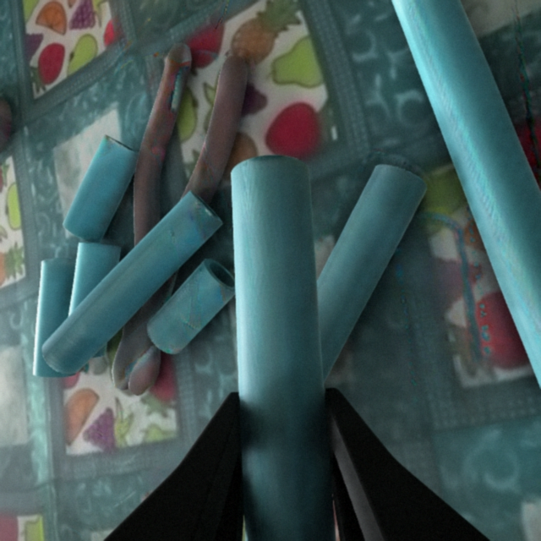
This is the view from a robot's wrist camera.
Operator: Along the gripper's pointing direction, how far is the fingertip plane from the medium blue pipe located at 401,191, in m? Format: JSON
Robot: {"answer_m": 0.064}
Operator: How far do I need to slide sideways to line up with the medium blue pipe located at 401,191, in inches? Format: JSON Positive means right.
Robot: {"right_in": 1.7}
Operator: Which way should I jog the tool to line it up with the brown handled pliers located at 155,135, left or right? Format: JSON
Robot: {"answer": "left"}
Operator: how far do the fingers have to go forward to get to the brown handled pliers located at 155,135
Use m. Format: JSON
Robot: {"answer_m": 0.142}
